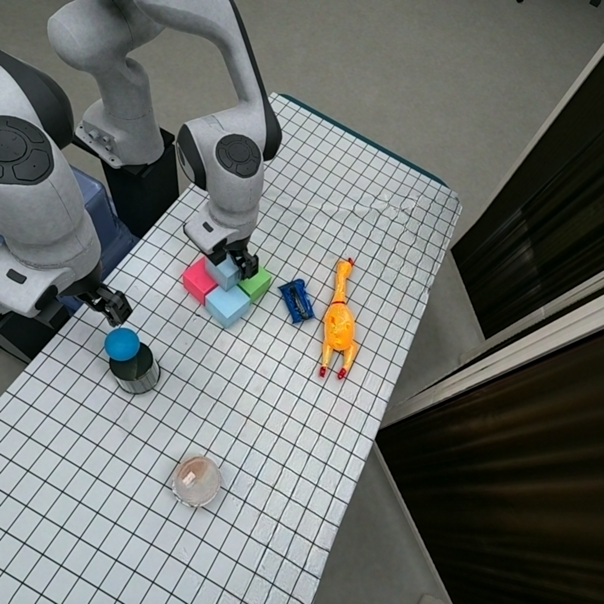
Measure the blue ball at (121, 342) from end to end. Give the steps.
Actual size ≈ 6.2 cm
Opposite edges: (121, 327), (121, 360)
Size in pixels = 360 − 327 = 33 px
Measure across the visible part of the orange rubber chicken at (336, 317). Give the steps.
Actual size ≈ 7.0 cm
Opposite edges: (324, 317), (353, 319)
Size in pixels = √((353 − 324)² + (319 − 317)²) = 29 px
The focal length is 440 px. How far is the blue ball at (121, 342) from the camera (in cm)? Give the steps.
Distance = focal length × actual size ÷ size in pixels = 440 × 6.2 ÷ 33 = 82.7 cm
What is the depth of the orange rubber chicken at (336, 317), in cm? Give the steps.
Distance = focal length × actual size ÷ size in pixels = 440 × 7.0 ÷ 29 = 106.2 cm
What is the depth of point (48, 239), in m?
0.435
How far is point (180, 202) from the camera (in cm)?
114.3
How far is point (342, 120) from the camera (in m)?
2.416
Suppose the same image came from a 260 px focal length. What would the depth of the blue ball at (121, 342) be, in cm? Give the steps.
Distance = focal length × actual size ÷ size in pixels = 260 × 6.2 ÷ 33 = 48.8 cm
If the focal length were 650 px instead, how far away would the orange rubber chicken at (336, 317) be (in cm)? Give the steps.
Distance = focal length × actual size ÷ size in pixels = 650 × 7.0 ÷ 29 = 156.9 cm
